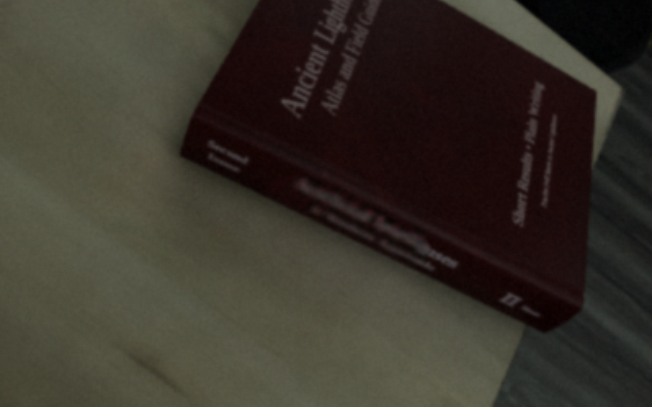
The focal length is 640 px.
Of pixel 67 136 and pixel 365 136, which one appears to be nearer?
pixel 67 136

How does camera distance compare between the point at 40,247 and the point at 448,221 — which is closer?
the point at 40,247

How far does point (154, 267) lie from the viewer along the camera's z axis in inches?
12.51

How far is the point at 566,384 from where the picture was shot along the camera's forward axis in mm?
1471

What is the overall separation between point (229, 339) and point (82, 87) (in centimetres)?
15.9

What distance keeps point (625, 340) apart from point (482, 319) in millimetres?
1452

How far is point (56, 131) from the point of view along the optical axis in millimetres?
337

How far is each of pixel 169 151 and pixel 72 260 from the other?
0.267ft

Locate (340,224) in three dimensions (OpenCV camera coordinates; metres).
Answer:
(0.008, 0.012, 0.358)

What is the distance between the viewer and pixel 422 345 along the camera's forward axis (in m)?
0.350

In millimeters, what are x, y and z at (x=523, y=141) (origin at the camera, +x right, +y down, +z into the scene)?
(129, -41, 412)

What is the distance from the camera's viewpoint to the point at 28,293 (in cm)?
29.1

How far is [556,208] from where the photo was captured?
391 mm

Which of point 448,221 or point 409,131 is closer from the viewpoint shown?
point 448,221

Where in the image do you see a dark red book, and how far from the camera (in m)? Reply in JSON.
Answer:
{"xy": [409, 172], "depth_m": 0.360}

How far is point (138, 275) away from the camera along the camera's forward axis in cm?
31.3

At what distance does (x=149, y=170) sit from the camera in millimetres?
345

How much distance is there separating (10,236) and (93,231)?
1.39 inches
